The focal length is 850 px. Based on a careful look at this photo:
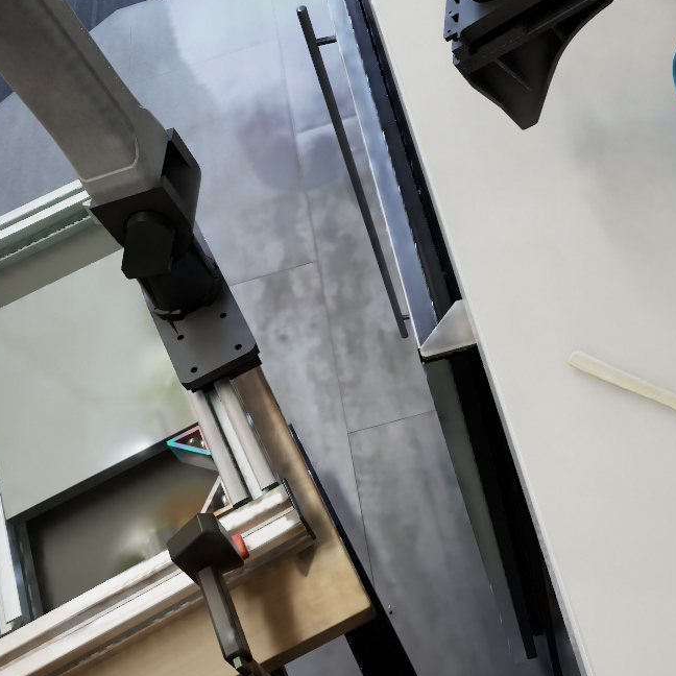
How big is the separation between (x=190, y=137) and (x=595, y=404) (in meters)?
1.939

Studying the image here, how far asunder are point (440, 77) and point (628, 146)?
7.25 inches

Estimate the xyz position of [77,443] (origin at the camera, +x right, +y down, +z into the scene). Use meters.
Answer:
(-0.215, 0.087, 0.709)

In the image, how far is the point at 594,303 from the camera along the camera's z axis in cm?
54.8

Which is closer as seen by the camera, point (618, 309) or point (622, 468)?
point (622, 468)

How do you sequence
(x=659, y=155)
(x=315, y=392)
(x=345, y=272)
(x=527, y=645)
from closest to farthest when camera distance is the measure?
1. (x=659, y=155)
2. (x=527, y=645)
3. (x=315, y=392)
4. (x=345, y=272)

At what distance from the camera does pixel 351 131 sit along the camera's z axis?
6.942 ft

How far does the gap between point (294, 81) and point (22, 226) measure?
153.0 centimetres

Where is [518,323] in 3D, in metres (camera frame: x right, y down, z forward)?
(0.118, -0.009, 0.553)

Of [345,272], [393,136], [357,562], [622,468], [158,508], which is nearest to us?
[622,468]

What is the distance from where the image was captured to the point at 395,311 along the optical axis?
1462 mm

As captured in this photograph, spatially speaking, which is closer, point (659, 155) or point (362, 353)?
point (659, 155)

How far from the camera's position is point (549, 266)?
576 millimetres

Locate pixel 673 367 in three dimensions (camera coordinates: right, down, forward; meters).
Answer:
(0.200, 0.018, 0.505)

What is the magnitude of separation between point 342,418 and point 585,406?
3.648ft

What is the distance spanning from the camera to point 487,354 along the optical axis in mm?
546

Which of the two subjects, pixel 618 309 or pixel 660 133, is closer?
pixel 618 309

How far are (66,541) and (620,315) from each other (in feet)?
1.531

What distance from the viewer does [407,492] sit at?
1.473m

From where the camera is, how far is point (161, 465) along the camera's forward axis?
72.0 centimetres

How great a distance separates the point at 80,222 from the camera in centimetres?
92.7

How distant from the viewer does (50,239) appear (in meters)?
0.926

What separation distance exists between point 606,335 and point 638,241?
0.266 ft
